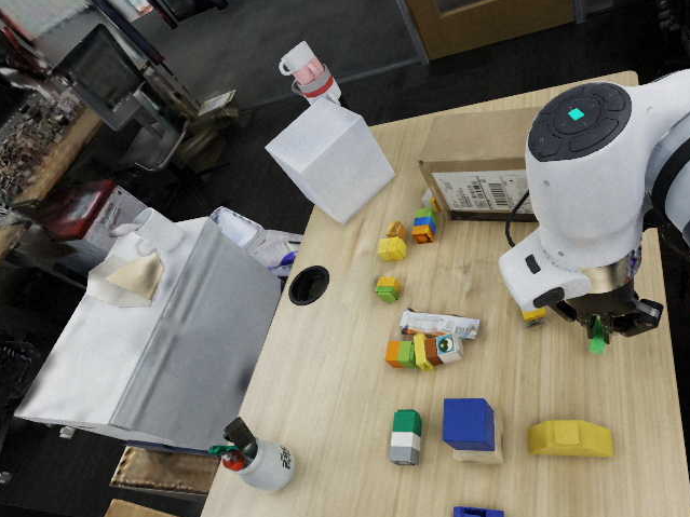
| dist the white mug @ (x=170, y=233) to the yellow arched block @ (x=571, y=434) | 956 mm |
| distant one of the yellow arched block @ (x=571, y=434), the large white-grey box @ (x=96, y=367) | The large white-grey box |
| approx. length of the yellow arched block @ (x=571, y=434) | 100 mm |
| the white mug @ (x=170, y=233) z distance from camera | 1052 mm |
